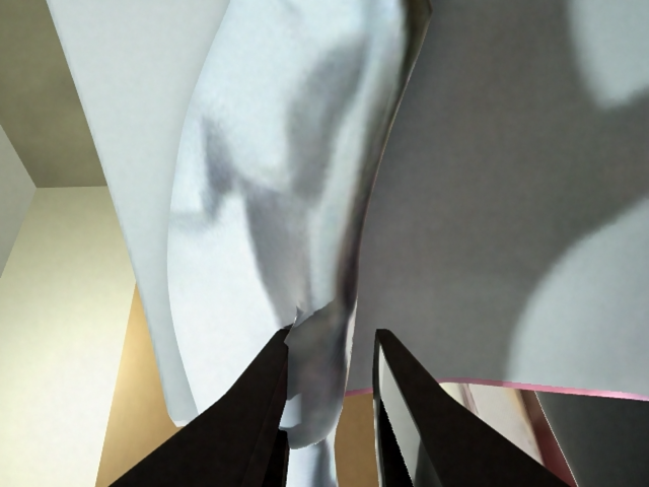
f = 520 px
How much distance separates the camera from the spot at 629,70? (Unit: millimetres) Approximately 116 mm.
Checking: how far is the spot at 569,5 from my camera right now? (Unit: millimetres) Approximately 108 mm.
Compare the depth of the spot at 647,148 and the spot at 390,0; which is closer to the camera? The spot at 390,0.
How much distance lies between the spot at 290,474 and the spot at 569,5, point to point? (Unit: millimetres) Approximately 132 mm.
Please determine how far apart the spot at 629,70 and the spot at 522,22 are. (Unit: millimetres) Approximately 28 mm.
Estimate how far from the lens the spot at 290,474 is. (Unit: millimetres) Approximately 144 mm.
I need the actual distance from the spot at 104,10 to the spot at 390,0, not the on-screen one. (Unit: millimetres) Approximately 59 mm.
